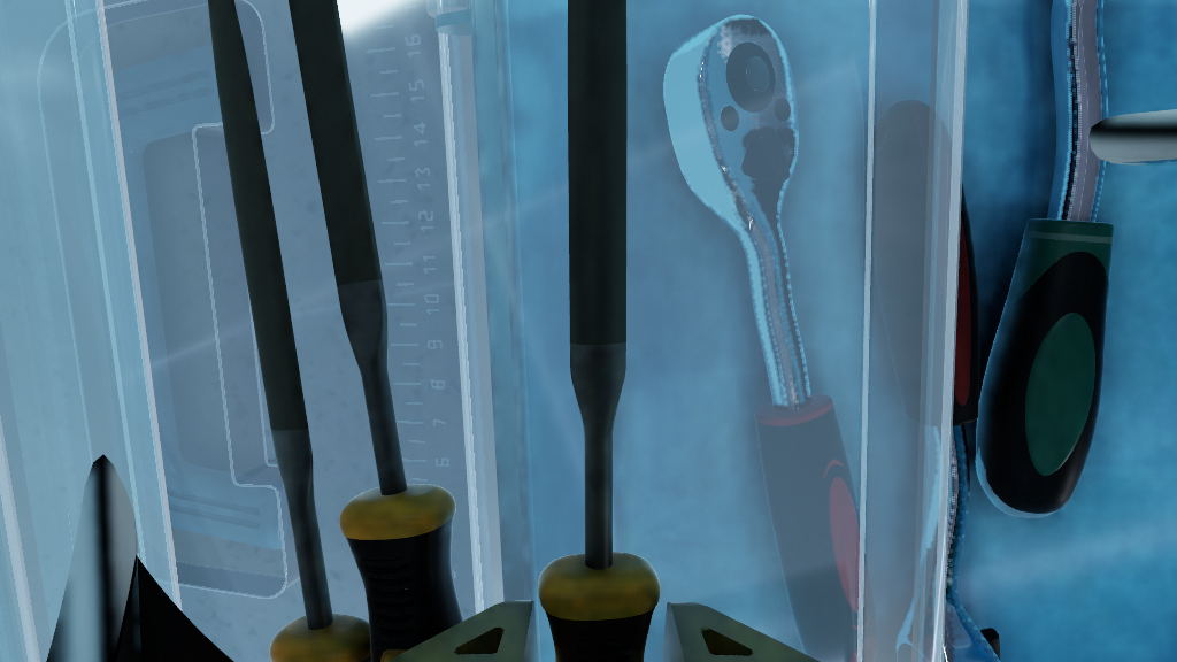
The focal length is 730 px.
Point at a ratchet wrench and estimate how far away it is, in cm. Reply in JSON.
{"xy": [1049, 447], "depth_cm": 14.5}
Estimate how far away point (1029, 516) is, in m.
0.15
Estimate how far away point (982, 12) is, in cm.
15.7
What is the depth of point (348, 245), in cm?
10.7
